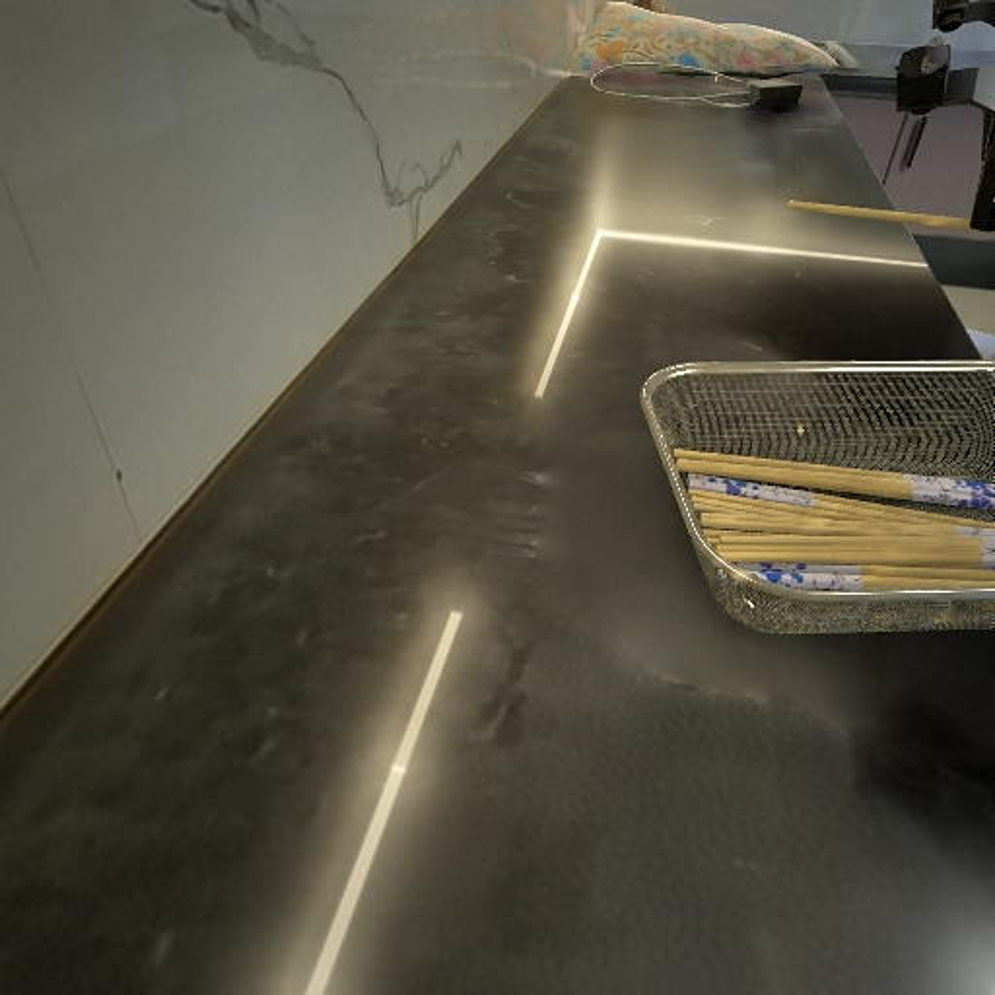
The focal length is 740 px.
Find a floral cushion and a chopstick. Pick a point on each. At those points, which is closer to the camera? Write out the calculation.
Floral cushion: at (718, 47), depth ~ 161.0 cm
Chopstick: at (889, 214), depth ~ 54.0 cm
Depths: 54.0 < 161.0
Answer: chopstick
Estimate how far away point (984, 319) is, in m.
1.160
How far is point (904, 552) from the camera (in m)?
0.419
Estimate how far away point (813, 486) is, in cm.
47.7
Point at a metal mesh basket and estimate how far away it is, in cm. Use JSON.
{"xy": [832, 597], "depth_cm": 32.5}
